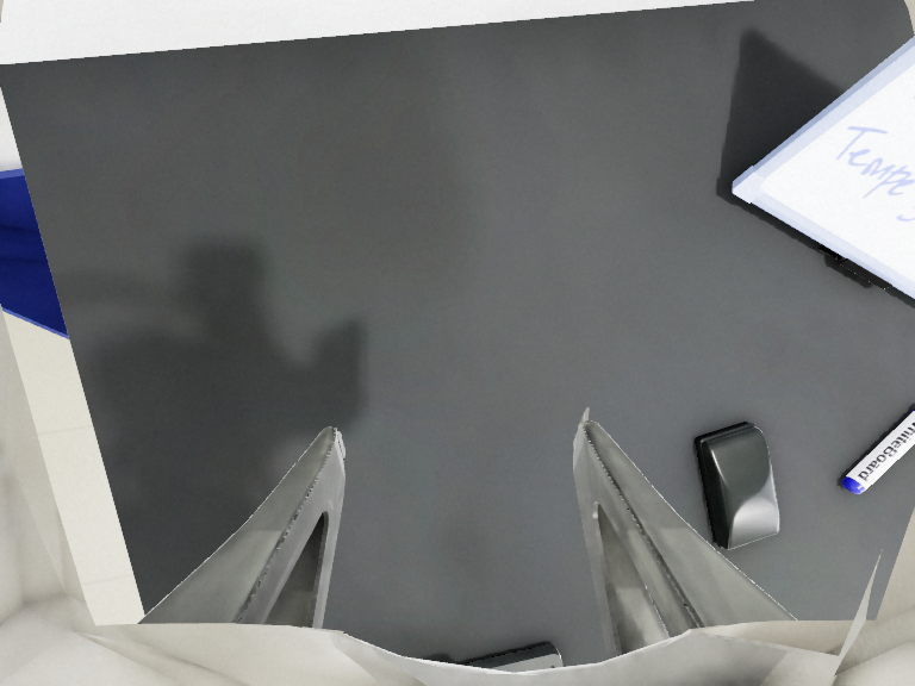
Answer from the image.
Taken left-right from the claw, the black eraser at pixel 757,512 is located 26.3 centimeters right.
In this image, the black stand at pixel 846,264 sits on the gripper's right.
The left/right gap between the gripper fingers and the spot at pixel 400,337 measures 4.6 centimeters left.
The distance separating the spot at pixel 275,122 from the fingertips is 30.5 centimeters.
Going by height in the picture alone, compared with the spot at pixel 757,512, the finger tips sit higher.
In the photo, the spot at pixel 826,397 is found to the right of the gripper.
